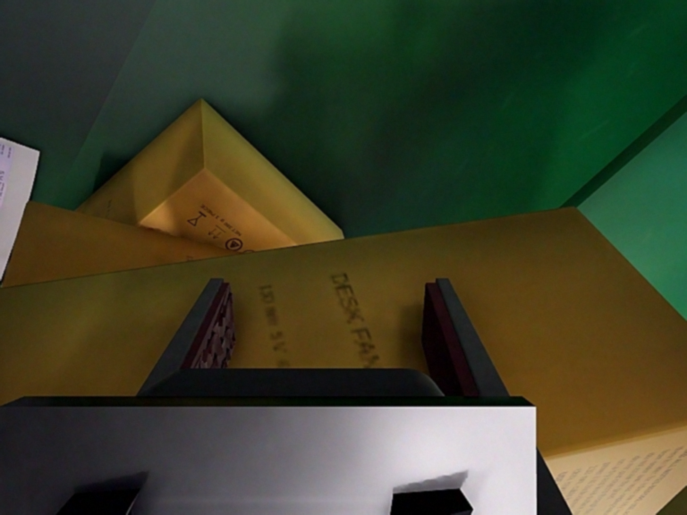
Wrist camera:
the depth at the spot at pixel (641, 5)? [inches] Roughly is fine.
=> ~15 in
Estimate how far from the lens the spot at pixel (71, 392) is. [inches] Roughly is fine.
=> ~5 in
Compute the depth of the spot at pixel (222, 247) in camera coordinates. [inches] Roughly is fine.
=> ~14 in
